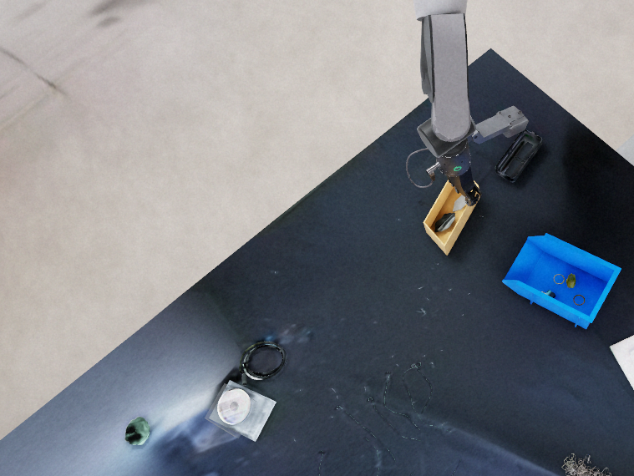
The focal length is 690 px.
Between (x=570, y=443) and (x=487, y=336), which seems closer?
(x=570, y=443)

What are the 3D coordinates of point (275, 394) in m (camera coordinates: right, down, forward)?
(-0.081, 0.304, 1.346)

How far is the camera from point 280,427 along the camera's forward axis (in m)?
1.32

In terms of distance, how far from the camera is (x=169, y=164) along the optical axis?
2.54 metres

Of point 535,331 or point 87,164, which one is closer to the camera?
point 535,331

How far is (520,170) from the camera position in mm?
1352

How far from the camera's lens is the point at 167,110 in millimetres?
2635

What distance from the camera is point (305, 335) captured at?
1.37 meters

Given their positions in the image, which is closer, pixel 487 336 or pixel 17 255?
pixel 487 336

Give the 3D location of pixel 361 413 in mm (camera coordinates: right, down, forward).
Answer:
(83, 328, 1288)

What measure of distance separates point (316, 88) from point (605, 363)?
5.185 feet

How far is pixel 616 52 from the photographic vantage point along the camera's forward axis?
2220 millimetres

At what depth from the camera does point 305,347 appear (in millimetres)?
1365

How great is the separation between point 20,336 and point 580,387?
6.372 ft

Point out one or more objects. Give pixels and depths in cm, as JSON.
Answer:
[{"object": "black open container", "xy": [525, 150], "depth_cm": 138.7}, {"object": "blue parts bin", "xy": [557, 254], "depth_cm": 127.3}, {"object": "clear square tag", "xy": [230, 402], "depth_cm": 134.4}]

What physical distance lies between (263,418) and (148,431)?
237 mm

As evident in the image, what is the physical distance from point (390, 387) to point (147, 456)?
50.0cm

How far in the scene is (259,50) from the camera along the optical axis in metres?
2.62
